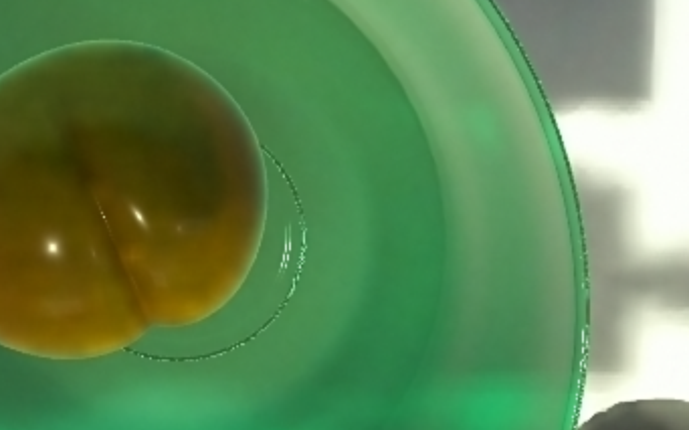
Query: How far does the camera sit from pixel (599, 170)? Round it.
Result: about 19 cm
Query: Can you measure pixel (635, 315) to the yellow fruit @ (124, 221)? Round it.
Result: about 12 cm
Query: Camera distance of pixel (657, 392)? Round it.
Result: about 20 cm
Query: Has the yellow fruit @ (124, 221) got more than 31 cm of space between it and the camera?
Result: nope
